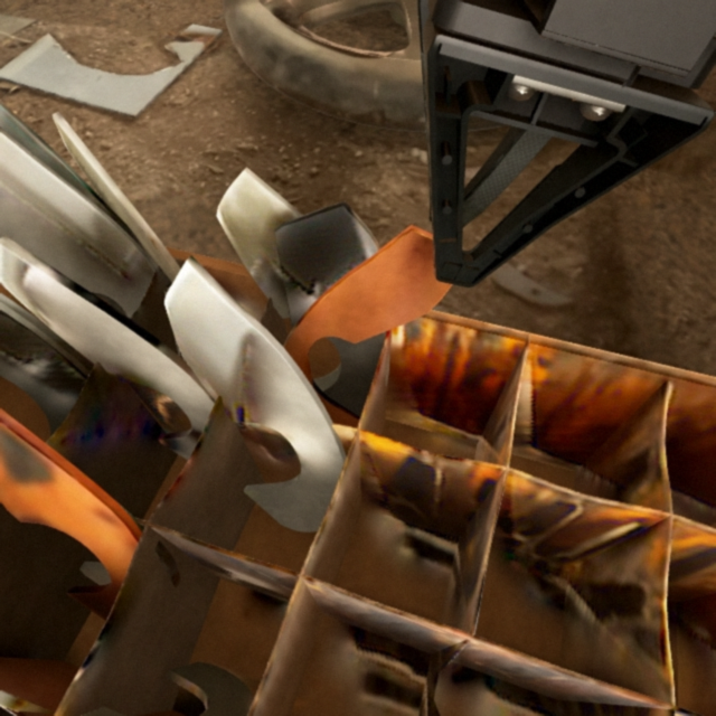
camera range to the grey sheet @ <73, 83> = 502mm
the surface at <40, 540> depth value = 209mm
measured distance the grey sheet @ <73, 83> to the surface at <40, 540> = 479mm
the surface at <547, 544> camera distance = 241mm
